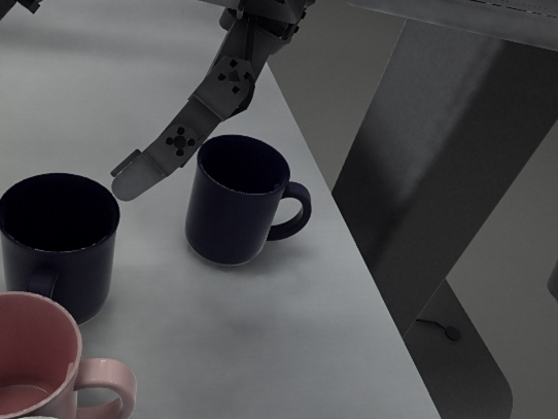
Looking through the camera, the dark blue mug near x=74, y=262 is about 372 millimeters away.
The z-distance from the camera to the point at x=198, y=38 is 823 millimeters.
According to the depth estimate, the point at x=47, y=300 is 334 millimeters from the camera.
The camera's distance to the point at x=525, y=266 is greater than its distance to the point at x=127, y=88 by 1168 millimeters.
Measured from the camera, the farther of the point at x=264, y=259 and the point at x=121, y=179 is the point at x=264, y=259.
